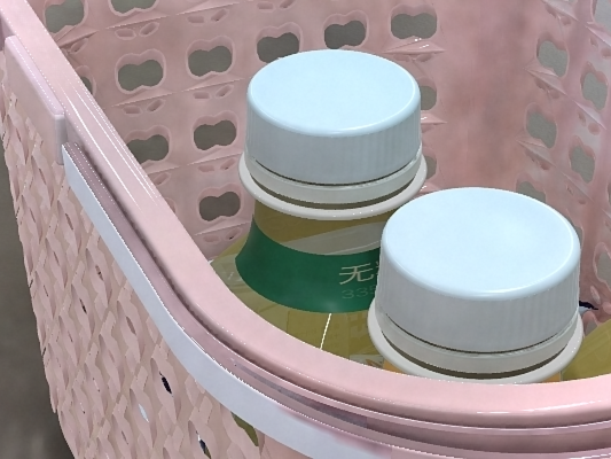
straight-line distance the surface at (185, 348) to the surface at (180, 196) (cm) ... 26
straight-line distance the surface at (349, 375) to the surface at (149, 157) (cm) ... 40
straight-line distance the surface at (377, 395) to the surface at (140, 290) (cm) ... 6
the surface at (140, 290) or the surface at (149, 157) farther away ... surface at (149, 157)
